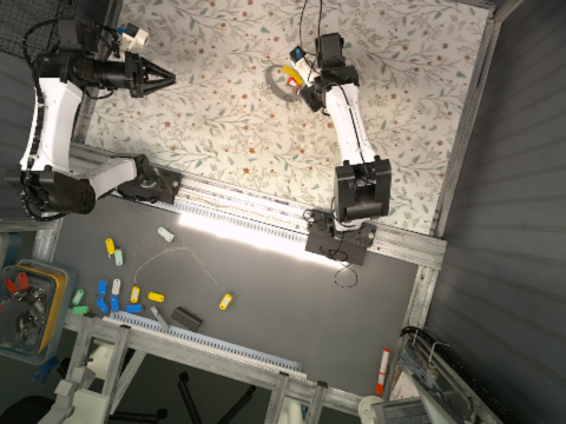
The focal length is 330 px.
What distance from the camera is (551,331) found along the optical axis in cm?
49.7

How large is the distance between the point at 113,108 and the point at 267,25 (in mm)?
548

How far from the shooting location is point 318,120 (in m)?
1.003

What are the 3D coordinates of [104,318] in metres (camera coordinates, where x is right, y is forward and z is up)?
(-0.553, 1.029, -0.330)

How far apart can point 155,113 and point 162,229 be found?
36.3cm

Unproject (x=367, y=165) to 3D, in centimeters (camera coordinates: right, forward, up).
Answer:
(14.2, 54.9, 7.9)

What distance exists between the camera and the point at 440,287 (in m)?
0.930

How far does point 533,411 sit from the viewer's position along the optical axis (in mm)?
488

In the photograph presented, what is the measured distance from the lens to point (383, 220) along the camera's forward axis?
3.225 ft

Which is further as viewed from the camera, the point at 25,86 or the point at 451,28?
the point at 451,28

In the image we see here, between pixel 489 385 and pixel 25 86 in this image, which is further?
pixel 25 86

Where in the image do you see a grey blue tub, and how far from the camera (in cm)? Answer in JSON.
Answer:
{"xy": [59, 319], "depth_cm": 101.8}

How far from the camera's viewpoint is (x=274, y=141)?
1011 millimetres

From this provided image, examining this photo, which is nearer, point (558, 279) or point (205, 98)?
point (558, 279)

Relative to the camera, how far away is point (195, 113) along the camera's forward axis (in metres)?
1.029

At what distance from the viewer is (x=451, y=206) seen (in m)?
1.015

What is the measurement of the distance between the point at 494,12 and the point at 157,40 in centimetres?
106.1

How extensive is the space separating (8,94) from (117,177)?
0.362m
